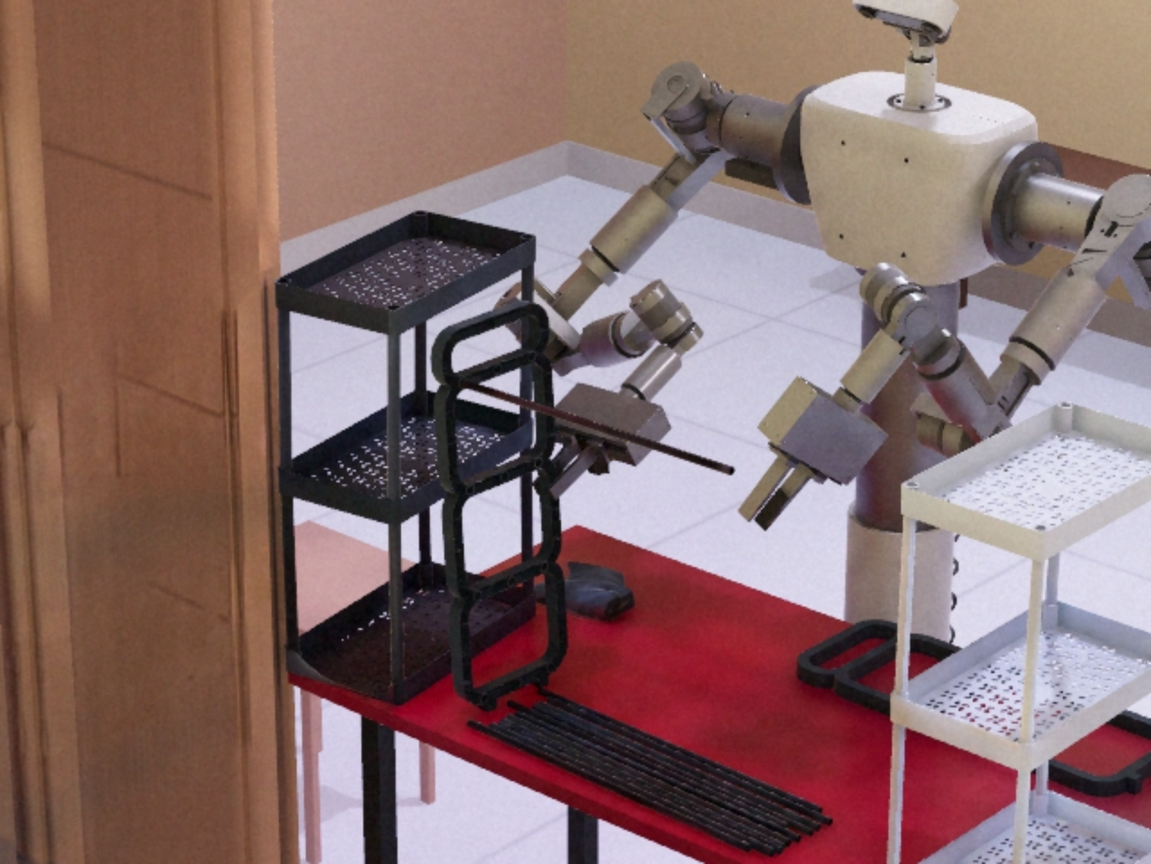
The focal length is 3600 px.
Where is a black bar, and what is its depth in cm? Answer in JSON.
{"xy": [619, 789], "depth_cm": 478.2}
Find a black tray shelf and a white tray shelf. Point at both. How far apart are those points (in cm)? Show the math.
Black tray shelf: pixel (380, 503), depth ≈ 490.9 cm
White tray shelf: pixel (1110, 438), depth ≈ 448.1 cm
Offset across the image ≈ 93.8 cm
Depth offset = 490.9 − 448.1 = 42.8 cm
Distance = √(offset across the image² + depth offset²) = √(93.8² + 42.8²) = 103.1 cm
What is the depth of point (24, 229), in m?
5.282
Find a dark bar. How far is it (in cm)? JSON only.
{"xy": [648, 443], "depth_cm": 458.9}
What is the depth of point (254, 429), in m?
5.063
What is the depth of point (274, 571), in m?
5.073
